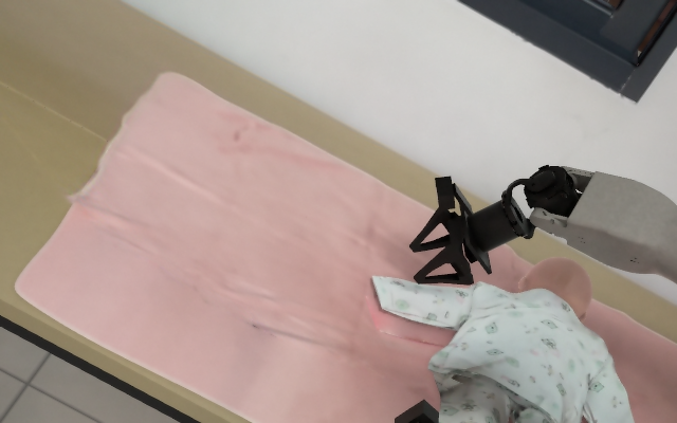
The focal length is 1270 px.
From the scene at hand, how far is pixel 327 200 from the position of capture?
195.2 centimetres

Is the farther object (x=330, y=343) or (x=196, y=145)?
(x=196, y=145)

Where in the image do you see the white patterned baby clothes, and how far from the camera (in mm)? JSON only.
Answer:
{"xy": [495, 342], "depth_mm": 1763}

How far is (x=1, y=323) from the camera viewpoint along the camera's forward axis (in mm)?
1531

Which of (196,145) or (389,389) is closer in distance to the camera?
(389,389)

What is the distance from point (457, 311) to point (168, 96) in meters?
0.566

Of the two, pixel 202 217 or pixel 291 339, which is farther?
pixel 202 217

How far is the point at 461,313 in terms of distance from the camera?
5.969 ft

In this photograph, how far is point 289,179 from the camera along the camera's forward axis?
1.950m

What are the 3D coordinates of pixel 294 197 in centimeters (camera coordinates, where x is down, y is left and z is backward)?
(-2.2, 6.6, -191.8)

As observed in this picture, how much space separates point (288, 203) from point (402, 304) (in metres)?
0.240

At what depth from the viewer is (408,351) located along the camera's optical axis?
1.747 metres

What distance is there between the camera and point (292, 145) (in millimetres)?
2032

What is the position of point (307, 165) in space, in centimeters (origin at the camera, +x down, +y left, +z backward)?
(-7.3, 4.9, -200.5)

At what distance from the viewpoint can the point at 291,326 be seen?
167.6 cm

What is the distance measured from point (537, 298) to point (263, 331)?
43.1 centimetres

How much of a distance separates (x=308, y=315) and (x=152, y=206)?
262 mm

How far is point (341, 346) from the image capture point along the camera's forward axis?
169.0 centimetres
